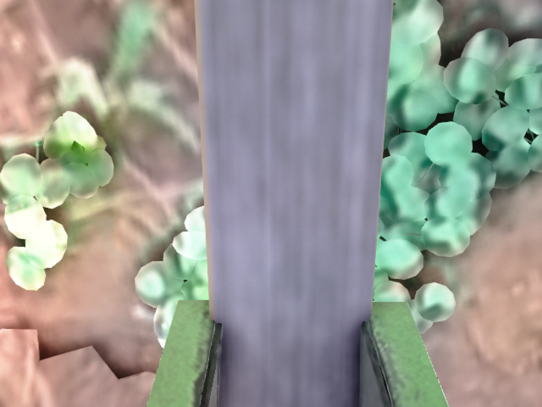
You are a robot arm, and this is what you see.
finger-to-green leafy plant at [439, 194] gap ... 10.8 cm
